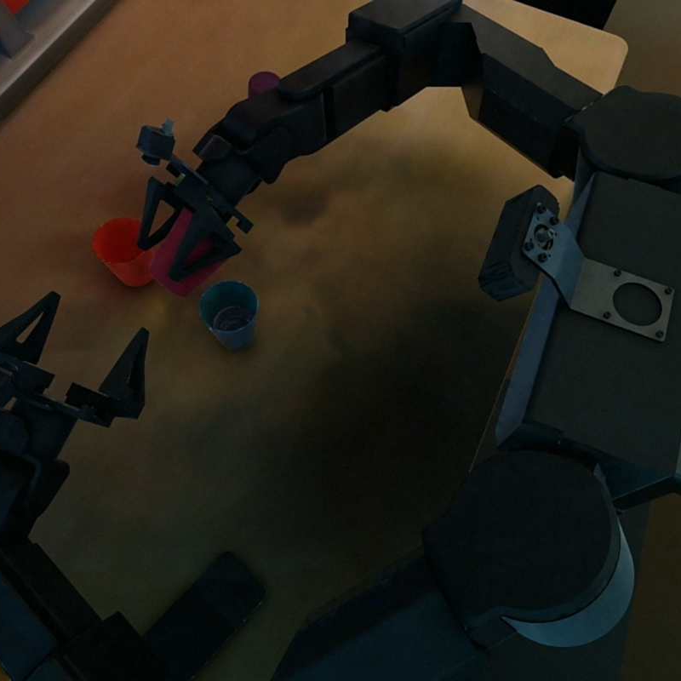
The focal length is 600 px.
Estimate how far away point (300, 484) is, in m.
0.77
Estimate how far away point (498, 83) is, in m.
0.68
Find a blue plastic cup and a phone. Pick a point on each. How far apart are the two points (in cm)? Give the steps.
Blue plastic cup: pixel (234, 300), depth ~ 82.7 cm
Phone: pixel (227, 598), depth ~ 70.0 cm
Offset across the image ~ 35.9 cm
Depth offset = 82.7 - 70.0 = 12.7 cm
Distance = sqrt(offset across the image**2 + depth offset**2) = sqrt(35.9**2 + 12.7**2) = 38.1 cm
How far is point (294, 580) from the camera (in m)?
0.72
